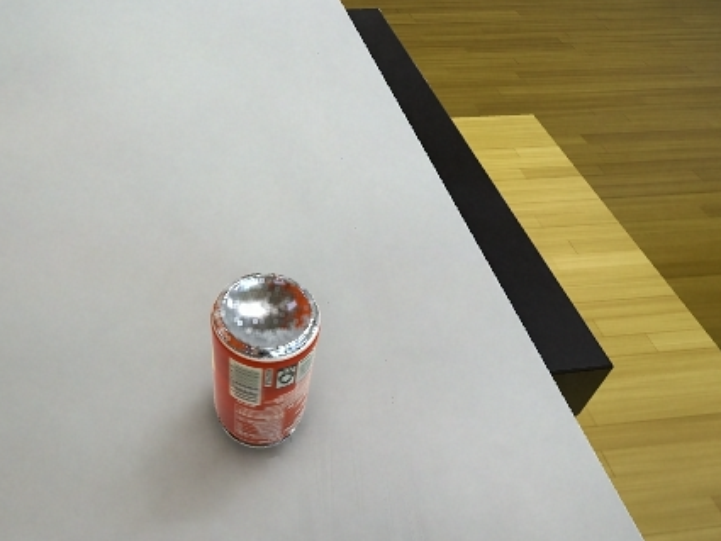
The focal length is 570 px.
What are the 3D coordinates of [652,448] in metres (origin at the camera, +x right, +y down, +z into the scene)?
(0.628, 0.391, 1.426)

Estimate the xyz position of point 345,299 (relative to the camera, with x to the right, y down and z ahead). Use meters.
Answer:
(-0.014, 0.021, 0.431)

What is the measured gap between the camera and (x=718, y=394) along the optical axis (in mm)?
1561

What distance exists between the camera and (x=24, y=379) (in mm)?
340

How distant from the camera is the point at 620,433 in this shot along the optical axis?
143.6cm

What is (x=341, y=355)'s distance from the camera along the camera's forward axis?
0.398m

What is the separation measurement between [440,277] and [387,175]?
0.411 ft

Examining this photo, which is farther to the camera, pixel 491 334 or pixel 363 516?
pixel 491 334

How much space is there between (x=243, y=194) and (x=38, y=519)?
294mm

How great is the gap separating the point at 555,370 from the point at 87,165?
1.390ft

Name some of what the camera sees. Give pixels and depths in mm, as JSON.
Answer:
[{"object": "red can", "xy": [263, 309], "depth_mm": 294}]

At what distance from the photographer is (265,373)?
0.906 ft

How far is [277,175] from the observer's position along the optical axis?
51.3 centimetres

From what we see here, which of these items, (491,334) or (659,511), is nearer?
(491,334)

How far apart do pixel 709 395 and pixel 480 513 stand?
1.428 meters

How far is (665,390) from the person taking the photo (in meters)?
1.539

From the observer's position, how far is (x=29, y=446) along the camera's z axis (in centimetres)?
31.4

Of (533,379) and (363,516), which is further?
(533,379)
